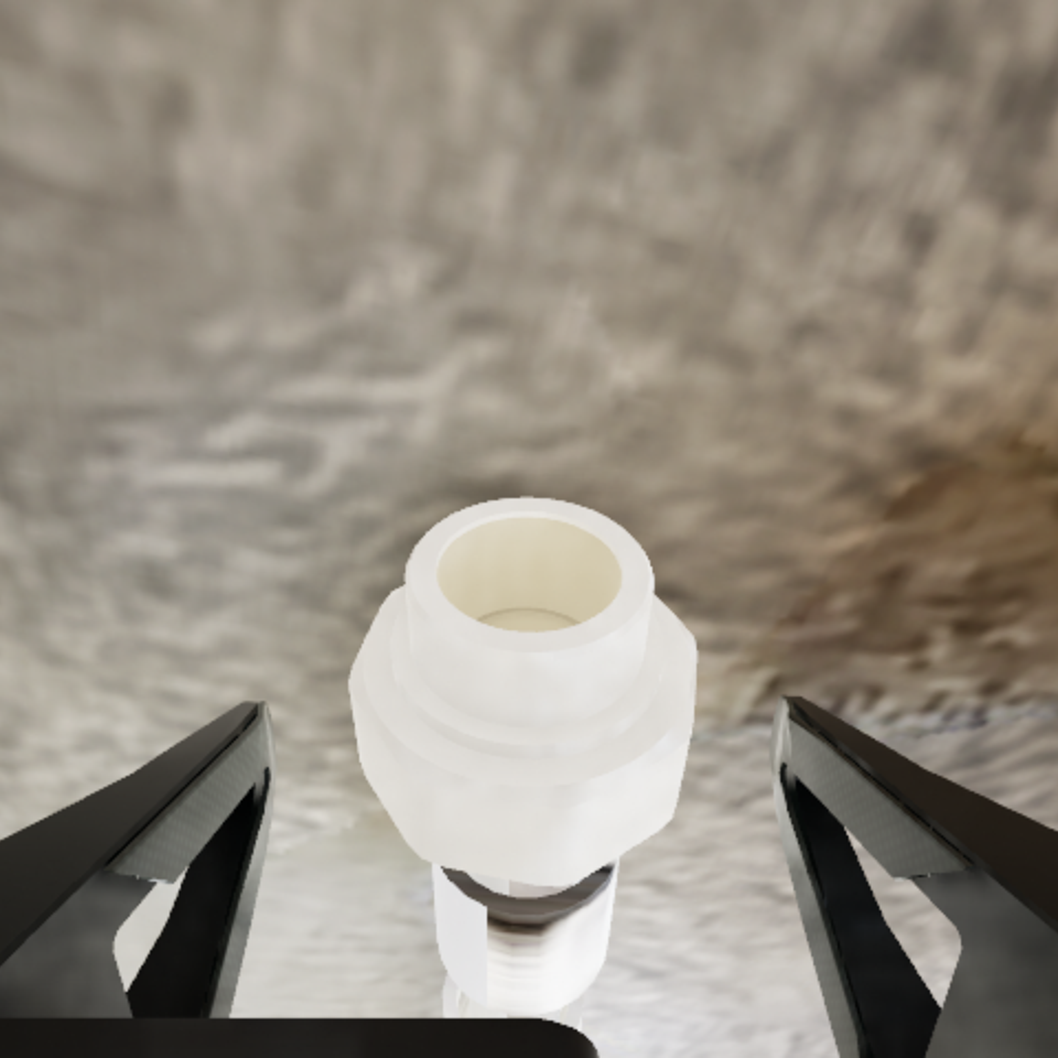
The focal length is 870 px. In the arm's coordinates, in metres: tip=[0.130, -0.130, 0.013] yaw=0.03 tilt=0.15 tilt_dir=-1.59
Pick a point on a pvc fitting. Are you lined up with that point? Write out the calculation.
Pvc fitting: at (569, 953)
Spot straight below the gripper: (525, 638)
Offset right in the picture ≈ 0.010 m
Offset up in the picture ≈ -0.073 m
Picture right, in the arm's axes = (cos(yaw), sin(yaw)) = (cos(0.03), sin(0.03)) = (1.000, 0.030)
Picture up, in the arm's axes = (-sin(yaw), cos(yaw)) = (-0.030, 1.000)
Move = offset right × picture right + offset up × picture up = 0.010 × (1.000, 0.030) + (-0.073) × (-0.030, 1.000) = (0.012, -0.073) m
Target = tip + move = (0.130, -0.130) + (0.012, -0.073) = (0.142, -0.203) m
Length of the move = √(0.012² + (-0.073)²) = 0.074 m
Lined up (within 0.02 m)? 0.074 ≥ 0.02, so no
